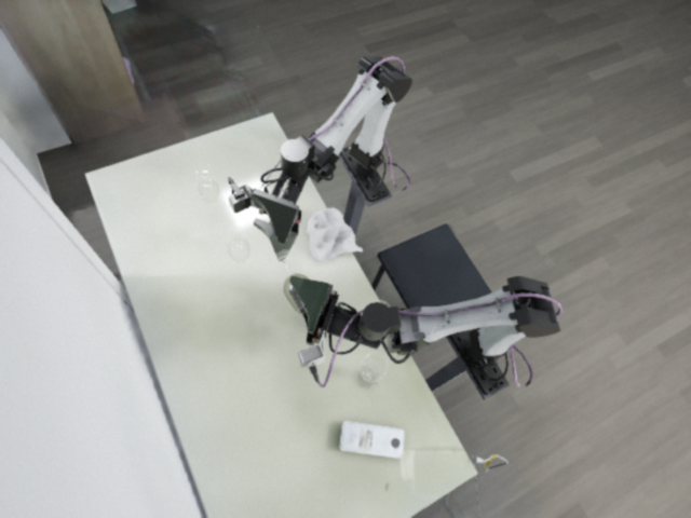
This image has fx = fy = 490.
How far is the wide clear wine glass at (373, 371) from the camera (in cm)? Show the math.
Physical size ≈ 6.1 cm
Endpoints: (362, 360), (381, 379)
Apparent size = √((381 − 362)² + (379 − 360)²) = 27 px
Distance from the camera = focal length × physical size ÷ apparent size = 490 × 6.1 ÷ 27 = 110.7 cm
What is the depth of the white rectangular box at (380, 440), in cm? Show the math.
Physical size ≈ 14.8 cm
Endpoints: (341, 435), (403, 444)
Apparent size = √((403 − 341)² + (444 − 435)²) = 63 px
Distance from the camera = focal length × physical size ÷ apparent size = 490 × 14.8 ÷ 63 = 115.1 cm
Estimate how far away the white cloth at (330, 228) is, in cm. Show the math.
Physical size ≈ 13.1 cm
Endpoints: (325, 208), (337, 254)
Apparent size = √((337 − 325)² + (254 − 208)²) = 48 px
Distance from the camera = focal length × physical size ÷ apparent size = 490 × 13.1 ÷ 48 = 133.7 cm
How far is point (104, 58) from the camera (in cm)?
195.0
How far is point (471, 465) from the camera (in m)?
1.162
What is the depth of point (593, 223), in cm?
240.6
